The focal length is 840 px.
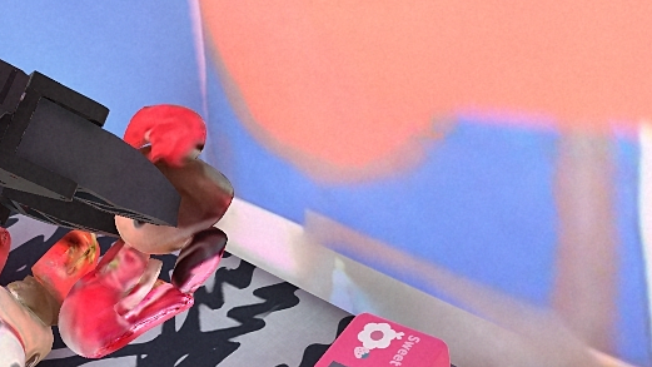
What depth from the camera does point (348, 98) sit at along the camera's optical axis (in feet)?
1.509

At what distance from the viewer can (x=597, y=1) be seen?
0.345 m

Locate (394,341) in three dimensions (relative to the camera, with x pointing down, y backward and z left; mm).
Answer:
(78, -415, -34)

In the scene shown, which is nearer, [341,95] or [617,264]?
[617,264]

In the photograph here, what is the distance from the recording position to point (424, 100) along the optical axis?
0.424 metres

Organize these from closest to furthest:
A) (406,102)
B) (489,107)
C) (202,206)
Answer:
(202,206) → (489,107) → (406,102)

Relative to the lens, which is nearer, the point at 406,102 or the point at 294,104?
the point at 406,102

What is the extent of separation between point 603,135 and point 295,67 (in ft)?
0.617

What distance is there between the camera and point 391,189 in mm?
460

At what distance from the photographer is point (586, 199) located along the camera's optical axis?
1.243 feet

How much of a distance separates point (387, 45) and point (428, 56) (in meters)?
0.026

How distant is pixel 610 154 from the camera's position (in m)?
0.364

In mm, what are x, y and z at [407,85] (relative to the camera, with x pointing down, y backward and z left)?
(-50, -429, -42)

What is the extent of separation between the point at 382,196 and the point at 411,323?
0.078 metres

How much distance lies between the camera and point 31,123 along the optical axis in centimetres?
31.6

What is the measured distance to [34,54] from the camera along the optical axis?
0.676 metres

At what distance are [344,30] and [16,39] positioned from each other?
356 millimetres

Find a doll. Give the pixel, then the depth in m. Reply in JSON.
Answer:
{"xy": [113, 294], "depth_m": 0.384}
